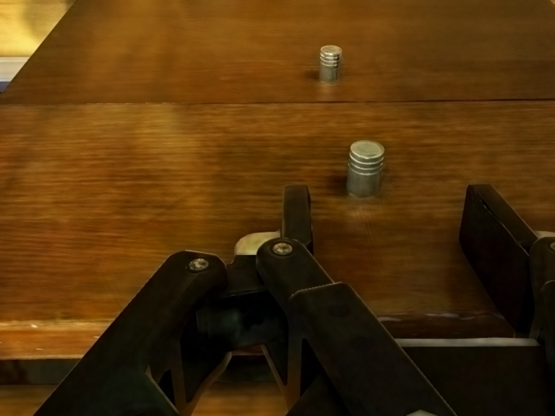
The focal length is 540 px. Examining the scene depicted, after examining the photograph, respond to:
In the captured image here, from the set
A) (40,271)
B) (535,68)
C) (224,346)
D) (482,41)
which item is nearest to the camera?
(224,346)

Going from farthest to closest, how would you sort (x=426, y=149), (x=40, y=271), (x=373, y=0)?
(x=373, y=0)
(x=426, y=149)
(x=40, y=271)

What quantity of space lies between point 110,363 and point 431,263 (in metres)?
0.105

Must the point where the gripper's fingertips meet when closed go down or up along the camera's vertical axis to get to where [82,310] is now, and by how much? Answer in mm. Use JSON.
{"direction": "down", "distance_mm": 28}

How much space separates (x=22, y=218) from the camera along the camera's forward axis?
18.0 cm

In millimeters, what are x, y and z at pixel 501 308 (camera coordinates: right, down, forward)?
(57, 25, 138)

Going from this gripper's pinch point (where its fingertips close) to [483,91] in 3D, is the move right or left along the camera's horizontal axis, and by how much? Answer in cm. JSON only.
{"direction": "right", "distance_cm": 7.8}

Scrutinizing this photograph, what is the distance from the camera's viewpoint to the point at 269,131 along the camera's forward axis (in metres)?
0.222

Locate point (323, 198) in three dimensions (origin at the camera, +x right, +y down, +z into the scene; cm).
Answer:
(1.6, -0.3, 18.8)

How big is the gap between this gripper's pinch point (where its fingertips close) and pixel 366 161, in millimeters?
19

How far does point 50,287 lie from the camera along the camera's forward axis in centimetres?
15.6

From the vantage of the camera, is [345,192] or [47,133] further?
[47,133]

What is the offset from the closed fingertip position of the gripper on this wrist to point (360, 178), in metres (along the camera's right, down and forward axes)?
(-0.005, -0.010, 0.015)

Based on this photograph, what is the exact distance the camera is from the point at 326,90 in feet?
0.959

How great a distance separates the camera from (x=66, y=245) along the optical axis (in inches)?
6.69

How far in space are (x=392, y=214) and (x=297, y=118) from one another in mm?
70

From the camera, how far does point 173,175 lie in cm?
19.9

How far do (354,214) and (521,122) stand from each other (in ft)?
0.319

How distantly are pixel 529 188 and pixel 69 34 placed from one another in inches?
11.38

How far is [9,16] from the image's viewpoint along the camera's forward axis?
1.187m

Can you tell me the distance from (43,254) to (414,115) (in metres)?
0.155

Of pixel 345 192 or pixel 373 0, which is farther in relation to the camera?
pixel 373 0

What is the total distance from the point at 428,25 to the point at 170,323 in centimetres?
32.5

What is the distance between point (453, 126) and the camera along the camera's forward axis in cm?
22.5

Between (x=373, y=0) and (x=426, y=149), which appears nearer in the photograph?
(x=426, y=149)

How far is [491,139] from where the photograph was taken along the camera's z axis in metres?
0.217

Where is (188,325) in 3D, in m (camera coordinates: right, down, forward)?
(-0.019, 0.026, 0.118)
